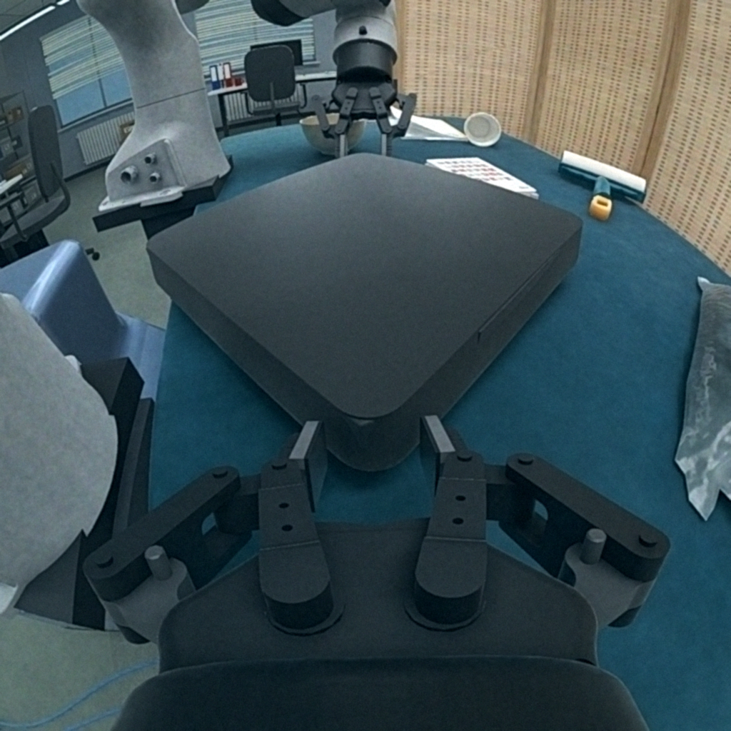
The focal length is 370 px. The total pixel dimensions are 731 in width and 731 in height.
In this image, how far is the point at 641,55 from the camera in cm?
47.3

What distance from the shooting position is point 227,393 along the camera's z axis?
22.4 centimetres

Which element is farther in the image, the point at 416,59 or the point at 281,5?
the point at 416,59

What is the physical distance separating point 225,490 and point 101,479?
112mm

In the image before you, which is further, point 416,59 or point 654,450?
point 416,59

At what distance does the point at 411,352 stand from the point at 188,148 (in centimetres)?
46.7

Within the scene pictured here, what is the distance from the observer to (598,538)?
6.4 centimetres

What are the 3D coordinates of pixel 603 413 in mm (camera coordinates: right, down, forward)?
(155, 31, 205)

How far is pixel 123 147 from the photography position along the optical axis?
389 millimetres

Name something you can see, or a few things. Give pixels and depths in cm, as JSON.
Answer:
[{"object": "white paper cup", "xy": [475, 128], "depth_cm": 68.4}, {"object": "black tray", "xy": [417, 287], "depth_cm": 19.4}]

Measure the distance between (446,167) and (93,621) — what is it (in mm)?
599

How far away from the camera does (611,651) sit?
0.362 ft

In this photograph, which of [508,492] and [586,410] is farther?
[586,410]

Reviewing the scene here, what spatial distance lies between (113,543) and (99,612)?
0.124 m

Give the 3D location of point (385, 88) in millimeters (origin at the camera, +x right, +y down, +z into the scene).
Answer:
(26, -349, 375)

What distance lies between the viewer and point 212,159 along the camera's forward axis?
45.0 centimetres

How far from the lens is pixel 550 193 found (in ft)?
1.528

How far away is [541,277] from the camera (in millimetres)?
217
